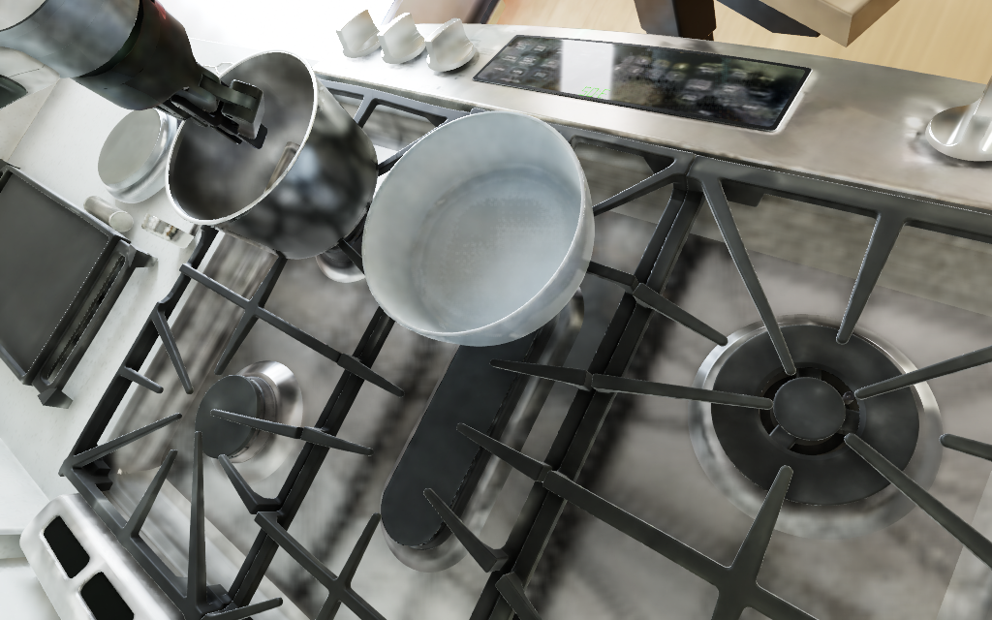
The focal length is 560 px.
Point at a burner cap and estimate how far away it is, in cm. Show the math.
Location: (816, 399)
Endpoints: (786, 431), (832, 386)
Size in pixels = √((832 − 786)² + (431 − 386)²) = 64 px
Actual size ≈ 4.0 cm
Distance from the camera = focal length × actual size / size in pixels = 560 × 4.0 / 64 = 35.0 cm
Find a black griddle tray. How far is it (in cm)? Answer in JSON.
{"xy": [34, 266], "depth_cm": 80.2}
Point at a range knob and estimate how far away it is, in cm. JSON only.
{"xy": [363, 29], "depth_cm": 65.2}
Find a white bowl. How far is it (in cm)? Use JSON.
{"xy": [522, 211], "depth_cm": 45.1}
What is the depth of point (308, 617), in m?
0.50
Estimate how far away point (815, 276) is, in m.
0.42
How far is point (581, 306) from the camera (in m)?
0.49
